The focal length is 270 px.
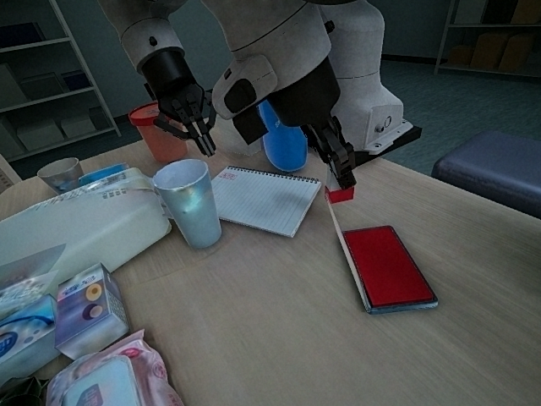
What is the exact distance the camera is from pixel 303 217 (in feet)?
1.411

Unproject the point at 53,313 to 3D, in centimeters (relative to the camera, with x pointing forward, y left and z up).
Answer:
(30.3, 24.6, -12.5)

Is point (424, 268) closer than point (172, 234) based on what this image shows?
Yes

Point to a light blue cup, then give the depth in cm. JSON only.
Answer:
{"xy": [174, 182], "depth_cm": 39.3}

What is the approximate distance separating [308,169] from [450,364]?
38.0cm

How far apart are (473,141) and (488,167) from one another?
10.3cm

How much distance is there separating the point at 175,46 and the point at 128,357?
436 millimetres

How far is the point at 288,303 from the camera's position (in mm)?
319

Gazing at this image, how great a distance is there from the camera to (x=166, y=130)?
0.454 m

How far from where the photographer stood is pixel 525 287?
30.0 cm

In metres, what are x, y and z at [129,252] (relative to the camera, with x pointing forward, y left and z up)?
(0.394, 0.208, -0.073)

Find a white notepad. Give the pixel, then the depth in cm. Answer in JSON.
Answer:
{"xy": [251, 201], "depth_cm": 46.9}

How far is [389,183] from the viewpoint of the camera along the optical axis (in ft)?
1.567

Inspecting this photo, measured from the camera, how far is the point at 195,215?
0.363 metres

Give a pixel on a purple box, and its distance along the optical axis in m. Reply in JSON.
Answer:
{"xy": [96, 304], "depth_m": 0.296}

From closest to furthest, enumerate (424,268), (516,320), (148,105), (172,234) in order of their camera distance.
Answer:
(516,320) < (424,268) < (172,234) < (148,105)

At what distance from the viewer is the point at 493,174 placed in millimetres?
469

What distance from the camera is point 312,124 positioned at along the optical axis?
286mm

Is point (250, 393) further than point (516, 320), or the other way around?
point (516, 320)

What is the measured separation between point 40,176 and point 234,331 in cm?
51.1
